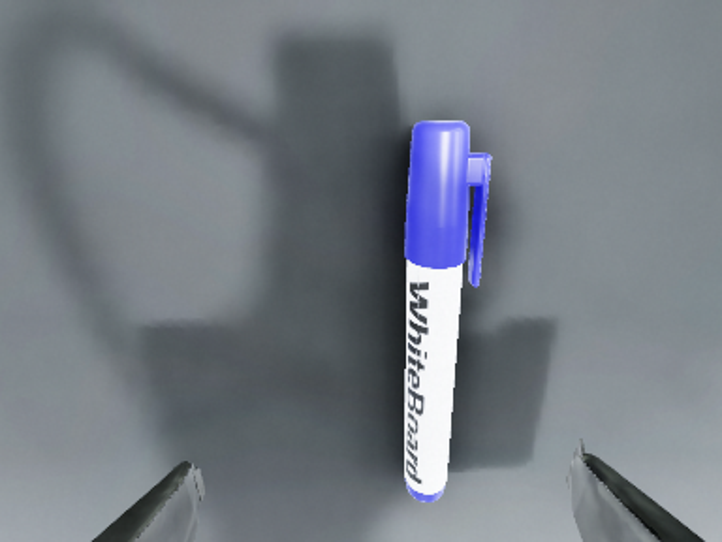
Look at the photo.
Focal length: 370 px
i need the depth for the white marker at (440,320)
Roughly 10.7 cm.
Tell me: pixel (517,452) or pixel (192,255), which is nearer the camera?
Pixel (192,255).
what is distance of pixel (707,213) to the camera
Roughly 11.2 cm.
